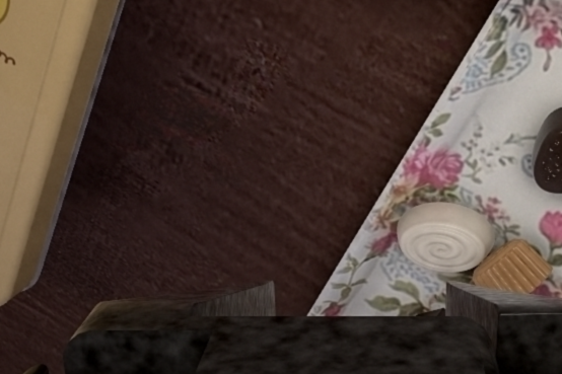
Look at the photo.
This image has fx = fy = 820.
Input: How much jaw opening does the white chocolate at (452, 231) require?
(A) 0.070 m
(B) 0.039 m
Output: (B) 0.039 m
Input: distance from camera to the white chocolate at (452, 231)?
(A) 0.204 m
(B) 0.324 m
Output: (B) 0.324 m
